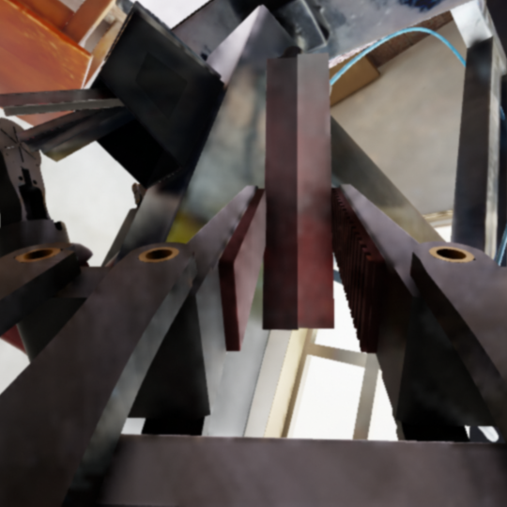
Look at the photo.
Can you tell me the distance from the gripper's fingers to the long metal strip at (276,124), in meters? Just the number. 0.040
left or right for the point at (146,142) left
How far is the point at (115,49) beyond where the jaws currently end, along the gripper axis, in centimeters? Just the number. 7.4
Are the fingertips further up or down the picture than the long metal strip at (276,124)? down
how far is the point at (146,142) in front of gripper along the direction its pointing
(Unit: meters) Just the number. 0.122
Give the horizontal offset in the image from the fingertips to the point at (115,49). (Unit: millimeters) left by 100
